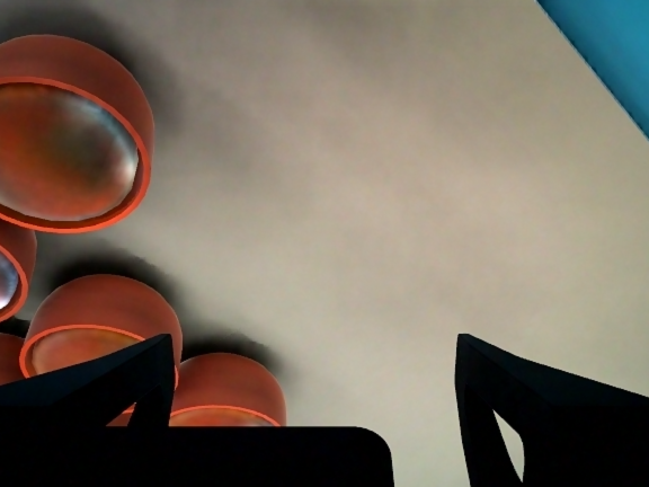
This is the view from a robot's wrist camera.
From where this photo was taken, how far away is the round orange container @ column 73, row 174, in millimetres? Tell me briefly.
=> It's 223 millimetres away.
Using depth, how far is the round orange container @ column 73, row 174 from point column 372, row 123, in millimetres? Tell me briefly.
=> 91 millimetres
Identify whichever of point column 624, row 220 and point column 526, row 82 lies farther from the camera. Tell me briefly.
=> The more distant is point column 624, row 220.
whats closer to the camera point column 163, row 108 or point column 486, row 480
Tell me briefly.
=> It's point column 486, row 480.
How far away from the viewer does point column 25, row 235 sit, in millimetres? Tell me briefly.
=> About 260 millimetres from the camera.
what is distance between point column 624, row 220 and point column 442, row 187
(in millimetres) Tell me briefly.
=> Around 67 millimetres, point to point.
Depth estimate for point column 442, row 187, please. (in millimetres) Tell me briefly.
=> About 271 millimetres from the camera.
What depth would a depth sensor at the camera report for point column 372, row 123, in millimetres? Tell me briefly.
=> 252 millimetres or so.
